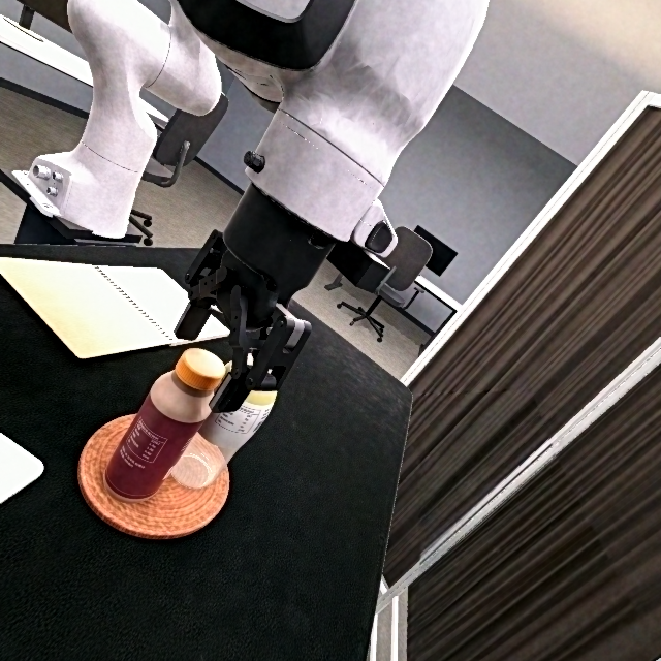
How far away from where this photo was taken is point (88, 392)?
441 mm

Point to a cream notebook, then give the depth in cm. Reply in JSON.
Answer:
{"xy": [135, 308], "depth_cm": 61.9}

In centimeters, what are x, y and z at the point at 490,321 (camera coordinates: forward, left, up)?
(122.3, -51.9, 2.9)

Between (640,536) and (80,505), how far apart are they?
913mm

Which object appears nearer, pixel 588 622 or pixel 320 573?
pixel 320 573

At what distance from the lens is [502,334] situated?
3.898ft

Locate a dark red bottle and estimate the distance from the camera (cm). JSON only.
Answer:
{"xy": [156, 417], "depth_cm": 31.5}

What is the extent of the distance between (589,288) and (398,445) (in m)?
0.73

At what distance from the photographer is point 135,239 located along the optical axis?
0.83 meters

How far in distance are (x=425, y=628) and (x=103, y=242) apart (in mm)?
1265

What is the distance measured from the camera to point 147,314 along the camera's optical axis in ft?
2.05

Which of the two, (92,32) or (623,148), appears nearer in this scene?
(92,32)

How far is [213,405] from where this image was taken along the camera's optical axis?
0.950 feet

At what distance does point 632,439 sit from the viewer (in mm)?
843

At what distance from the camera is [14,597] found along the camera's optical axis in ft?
0.87

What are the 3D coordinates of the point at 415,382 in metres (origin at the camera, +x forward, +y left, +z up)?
(1.364, -0.309, -0.189)

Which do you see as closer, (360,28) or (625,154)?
(360,28)

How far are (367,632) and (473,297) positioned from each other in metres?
1.07

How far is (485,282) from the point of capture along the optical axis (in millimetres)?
1250
